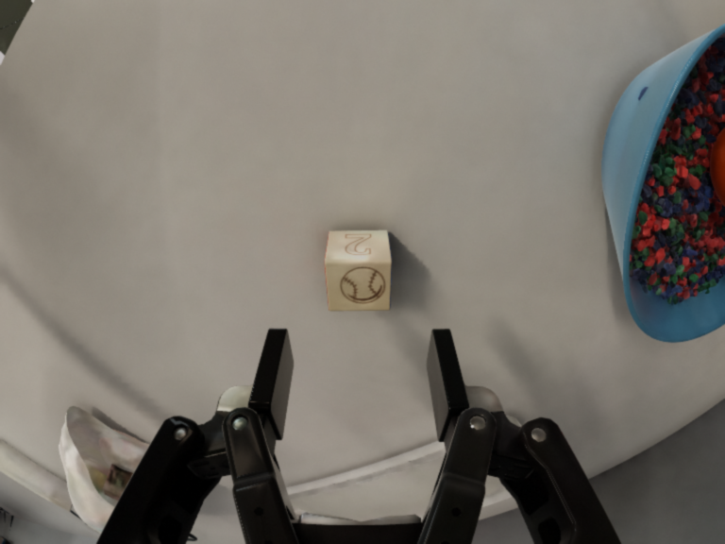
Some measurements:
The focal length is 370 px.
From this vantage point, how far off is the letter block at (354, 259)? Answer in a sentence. The depth is 16.3 cm.
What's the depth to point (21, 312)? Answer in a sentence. The depth is 22.5 cm.
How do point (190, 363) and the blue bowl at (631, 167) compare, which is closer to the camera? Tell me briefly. The blue bowl at (631, 167), I think.
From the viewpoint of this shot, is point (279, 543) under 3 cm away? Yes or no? no
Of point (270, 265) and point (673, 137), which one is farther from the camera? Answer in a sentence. The more distant is point (270, 265).
